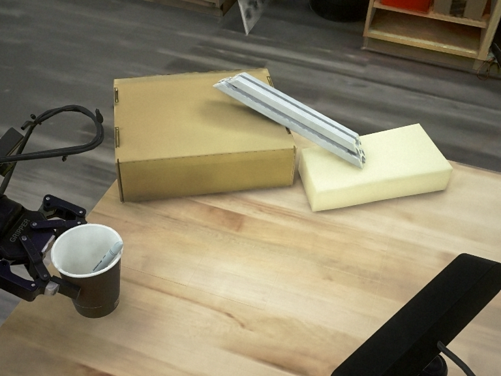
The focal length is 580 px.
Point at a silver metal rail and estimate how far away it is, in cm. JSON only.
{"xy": [291, 113], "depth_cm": 100.1}
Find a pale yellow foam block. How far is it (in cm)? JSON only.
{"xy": [336, 179], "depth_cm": 98.1}
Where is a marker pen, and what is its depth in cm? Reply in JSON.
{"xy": [102, 266], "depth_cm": 73.7}
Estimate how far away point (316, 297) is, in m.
0.861
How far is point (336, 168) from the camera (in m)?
1.001
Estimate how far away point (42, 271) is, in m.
0.709
